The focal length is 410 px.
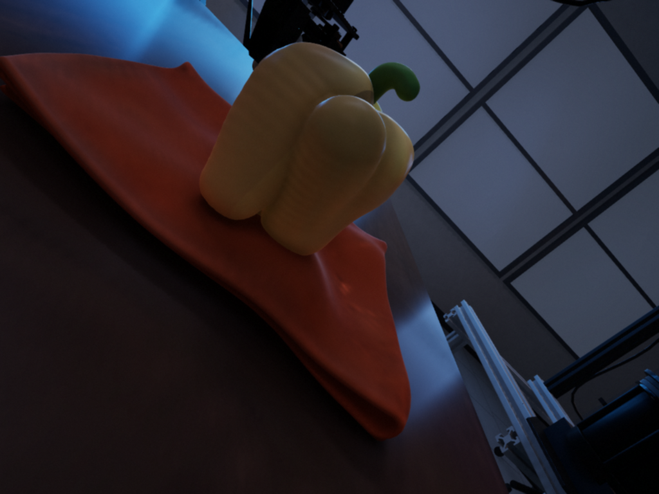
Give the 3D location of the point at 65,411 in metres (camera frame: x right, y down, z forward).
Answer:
(-0.041, 0.025, 0.063)

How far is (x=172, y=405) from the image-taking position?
0.079 meters

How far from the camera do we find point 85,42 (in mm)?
174

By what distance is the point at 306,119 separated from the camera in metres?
0.105

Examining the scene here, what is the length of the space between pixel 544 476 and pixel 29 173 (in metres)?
0.395

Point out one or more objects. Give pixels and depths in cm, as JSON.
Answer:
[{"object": "orange towel", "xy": [318, 294], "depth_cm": 12.8}, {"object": "yellow bell pepper toy", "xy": [331, 121], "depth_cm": 9.7}]

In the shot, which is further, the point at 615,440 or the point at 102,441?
the point at 615,440

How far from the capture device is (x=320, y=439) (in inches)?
4.16

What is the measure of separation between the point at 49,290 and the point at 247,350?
0.048 meters

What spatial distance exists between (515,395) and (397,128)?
38.6 cm

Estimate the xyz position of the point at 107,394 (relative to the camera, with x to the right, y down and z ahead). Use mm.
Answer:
(-38, 25, 70)

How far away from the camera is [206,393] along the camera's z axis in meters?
0.087

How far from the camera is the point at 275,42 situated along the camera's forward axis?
28.4cm

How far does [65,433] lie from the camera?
0.061m

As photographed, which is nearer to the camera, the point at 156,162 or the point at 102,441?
the point at 102,441

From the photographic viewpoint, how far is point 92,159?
0.097 meters

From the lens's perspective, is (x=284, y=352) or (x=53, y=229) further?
(x=284, y=352)

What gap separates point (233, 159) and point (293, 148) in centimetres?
1.6
